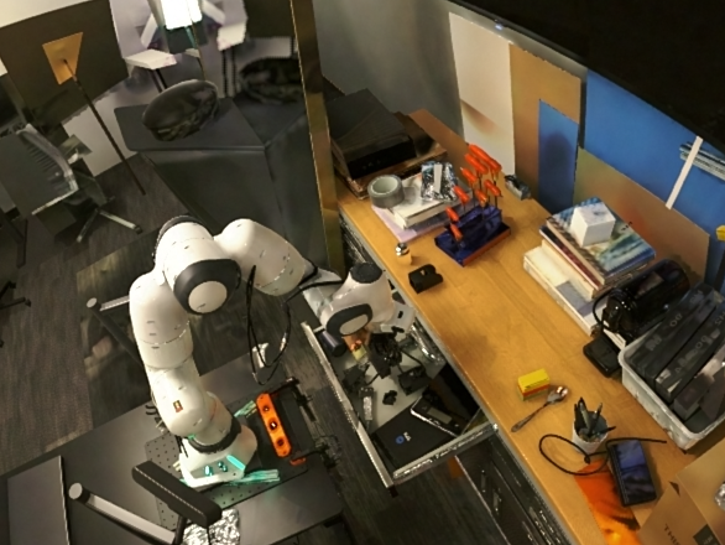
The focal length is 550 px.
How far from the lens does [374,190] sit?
5.432 ft

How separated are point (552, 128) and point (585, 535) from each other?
136.4cm

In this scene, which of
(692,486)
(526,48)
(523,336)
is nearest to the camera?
(692,486)

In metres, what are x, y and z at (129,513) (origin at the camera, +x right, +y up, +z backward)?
(-0.403, -0.413, -0.834)

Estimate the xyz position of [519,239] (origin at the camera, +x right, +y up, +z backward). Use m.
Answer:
(0.448, 0.098, -1.545)

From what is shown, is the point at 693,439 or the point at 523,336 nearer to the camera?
the point at 693,439

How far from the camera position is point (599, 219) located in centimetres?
121.7

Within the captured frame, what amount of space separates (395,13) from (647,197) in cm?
170.8

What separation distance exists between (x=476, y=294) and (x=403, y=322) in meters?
0.269

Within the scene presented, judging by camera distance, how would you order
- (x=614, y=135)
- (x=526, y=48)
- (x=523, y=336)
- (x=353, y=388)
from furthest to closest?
(x=526, y=48) > (x=614, y=135) > (x=353, y=388) > (x=523, y=336)

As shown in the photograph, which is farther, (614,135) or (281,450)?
(614,135)

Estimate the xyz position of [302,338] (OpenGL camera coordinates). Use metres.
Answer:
(-0.292, -0.322, -2.667)

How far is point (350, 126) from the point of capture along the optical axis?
171.3 centimetres

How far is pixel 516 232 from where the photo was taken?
5.137 ft

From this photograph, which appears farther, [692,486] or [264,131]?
[264,131]

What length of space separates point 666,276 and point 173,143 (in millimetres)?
2313

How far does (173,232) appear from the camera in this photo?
0.962 m

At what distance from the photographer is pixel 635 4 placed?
1.024 meters

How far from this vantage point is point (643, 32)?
1047 mm

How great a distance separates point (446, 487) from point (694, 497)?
1431 mm

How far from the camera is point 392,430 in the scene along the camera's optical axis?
4.475ft

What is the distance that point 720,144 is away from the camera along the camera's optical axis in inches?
39.03

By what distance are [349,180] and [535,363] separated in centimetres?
83.9
